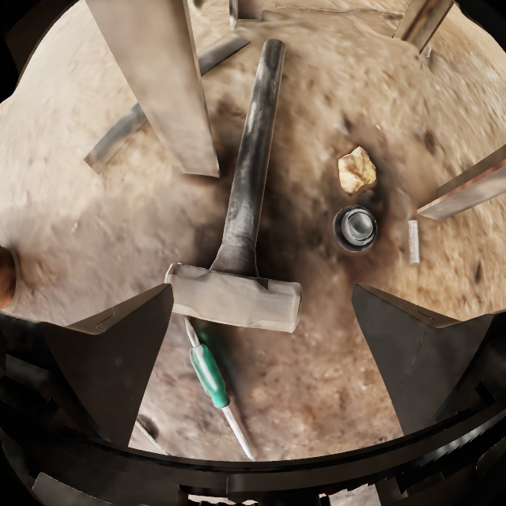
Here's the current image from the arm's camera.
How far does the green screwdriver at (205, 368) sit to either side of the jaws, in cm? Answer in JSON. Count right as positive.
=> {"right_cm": -4.4}
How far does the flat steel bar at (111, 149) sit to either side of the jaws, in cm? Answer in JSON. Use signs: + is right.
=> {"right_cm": -15.1}
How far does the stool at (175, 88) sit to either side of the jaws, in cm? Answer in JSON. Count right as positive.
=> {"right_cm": -4.3}
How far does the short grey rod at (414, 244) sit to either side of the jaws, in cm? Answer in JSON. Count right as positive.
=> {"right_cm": 15.2}
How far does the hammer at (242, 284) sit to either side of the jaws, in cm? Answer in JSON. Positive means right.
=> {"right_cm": -1.2}
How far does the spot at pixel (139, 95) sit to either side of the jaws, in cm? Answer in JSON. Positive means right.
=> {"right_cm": -6.6}
